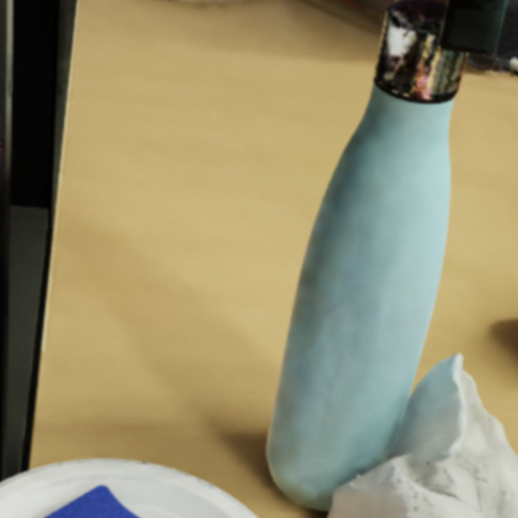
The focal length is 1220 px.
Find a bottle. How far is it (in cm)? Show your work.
Pixel: (388, 263)
Edge pixels: (297, 281), (432, 312)
Span in pixels = sqrt((432 - 297)**2 + (312 - 281)**2) = 139 px
Physical span ~ 6.6 cm
Distance = focal length * physical span / span in pixels = 1220 * 6.6 / 139 = 57.9 cm
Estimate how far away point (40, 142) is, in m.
2.156
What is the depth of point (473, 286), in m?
0.851
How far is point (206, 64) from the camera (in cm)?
109.3
